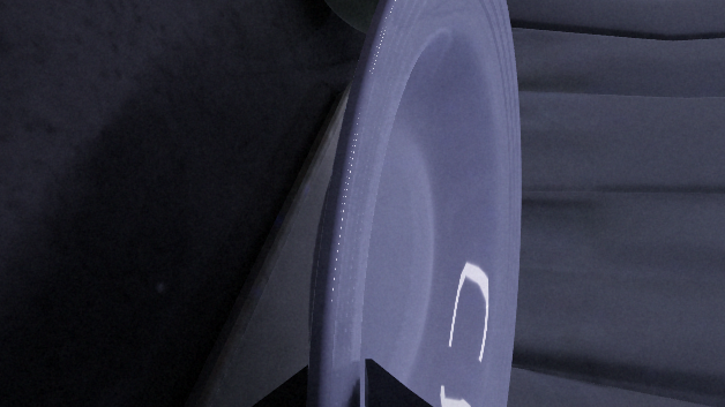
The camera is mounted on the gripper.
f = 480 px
- What's the as-the-crow-flies distance from pixel (57, 386) to pixel (584, 236)?
(A) 30 inches
(B) 14 inches
(C) 20 inches
(D) 9 inches
- (C)
- Say the depth of pixel (57, 386).
(A) 3 inches
(B) 6 inches
(C) 1 inch
(D) 12 inches
- (B)
- Which one is closer to the lens, pixel (576, 206) or pixel (585, 370), in this image?
(A) pixel (585, 370)
(B) pixel (576, 206)
- (A)
